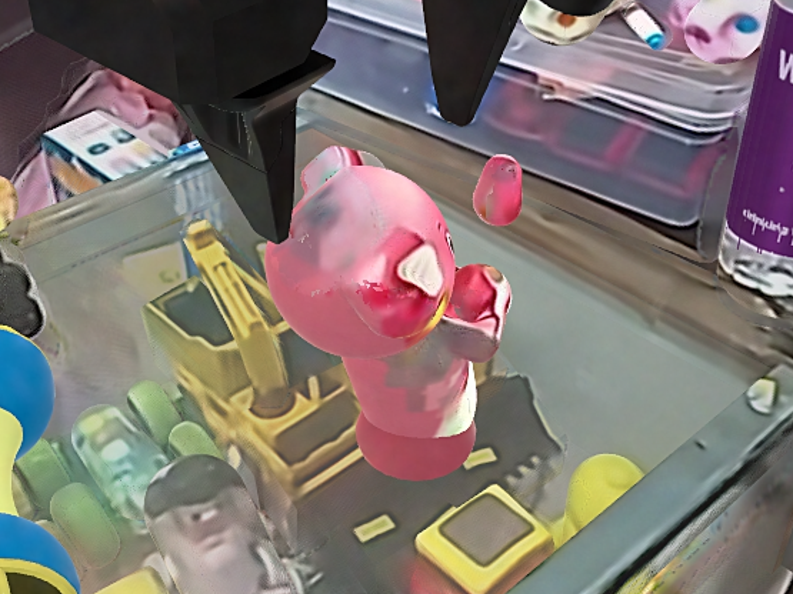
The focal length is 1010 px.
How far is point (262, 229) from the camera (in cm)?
28.9
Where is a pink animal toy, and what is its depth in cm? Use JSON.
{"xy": [340, 260], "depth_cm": 34.6}
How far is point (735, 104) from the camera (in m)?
0.493
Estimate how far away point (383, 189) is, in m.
0.353
